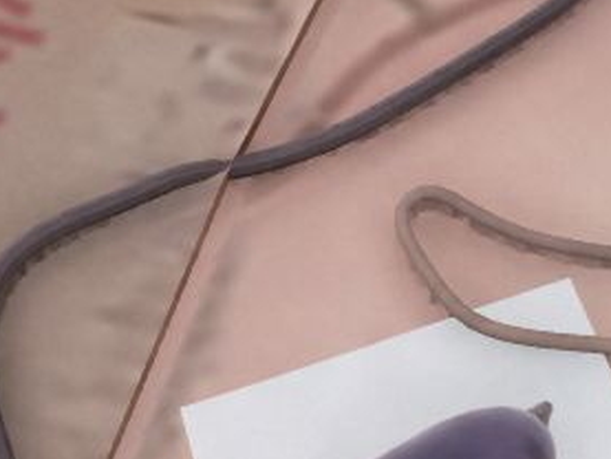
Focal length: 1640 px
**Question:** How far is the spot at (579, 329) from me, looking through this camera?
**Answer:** 296 mm

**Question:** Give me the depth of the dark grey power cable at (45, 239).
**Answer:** 302 mm

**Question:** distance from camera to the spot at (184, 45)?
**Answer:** 330 mm

